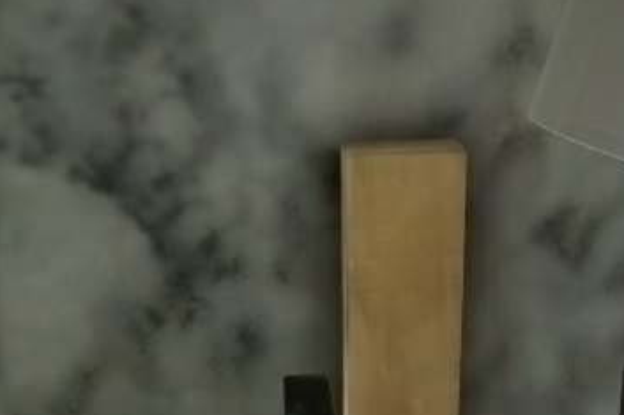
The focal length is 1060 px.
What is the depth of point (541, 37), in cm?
22.1
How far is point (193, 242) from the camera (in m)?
0.235
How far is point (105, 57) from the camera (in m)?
0.221
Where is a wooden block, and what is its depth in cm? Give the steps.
Pixel: (400, 338)
Endpoints: (343, 313), (460, 313)
Apparent size = 460 - 343 = 117 px
Physical size ≈ 2.5 cm
Distance = focal length * physical size / apparent size = 1060 * 2.5 / 117 = 22.6 cm
